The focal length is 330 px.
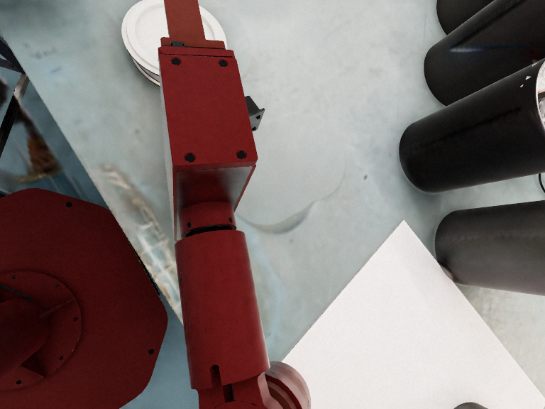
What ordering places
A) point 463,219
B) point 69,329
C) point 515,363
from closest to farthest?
point 463,219
point 515,363
point 69,329

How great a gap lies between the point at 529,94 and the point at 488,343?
31.1 cm

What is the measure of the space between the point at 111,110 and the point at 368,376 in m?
0.375

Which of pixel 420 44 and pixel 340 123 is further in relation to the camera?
pixel 420 44

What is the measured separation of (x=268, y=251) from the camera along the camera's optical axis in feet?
1.096

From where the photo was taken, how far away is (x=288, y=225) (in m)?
0.344

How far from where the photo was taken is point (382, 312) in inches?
14.34

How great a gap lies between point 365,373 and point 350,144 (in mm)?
254

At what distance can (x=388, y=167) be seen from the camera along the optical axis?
0.392 metres

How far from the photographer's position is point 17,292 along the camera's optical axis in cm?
73.0

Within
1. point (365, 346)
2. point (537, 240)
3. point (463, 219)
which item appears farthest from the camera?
point (463, 219)

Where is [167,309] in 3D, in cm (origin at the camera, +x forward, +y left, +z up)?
(105.6, 33.7, -33.8)

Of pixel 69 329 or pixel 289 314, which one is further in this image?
pixel 69 329

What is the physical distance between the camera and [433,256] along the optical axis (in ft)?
1.303

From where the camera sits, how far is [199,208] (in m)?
0.206

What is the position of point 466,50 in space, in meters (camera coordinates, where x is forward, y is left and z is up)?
(0.365, -0.220, 0.175)

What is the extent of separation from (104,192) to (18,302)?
23.66 inches

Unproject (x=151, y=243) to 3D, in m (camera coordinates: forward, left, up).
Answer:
(0.301, 0.111, -0.036)

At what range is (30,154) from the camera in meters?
0.990

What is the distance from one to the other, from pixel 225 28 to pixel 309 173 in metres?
0.179

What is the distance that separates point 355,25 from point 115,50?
277mm

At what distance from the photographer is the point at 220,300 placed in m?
0.184
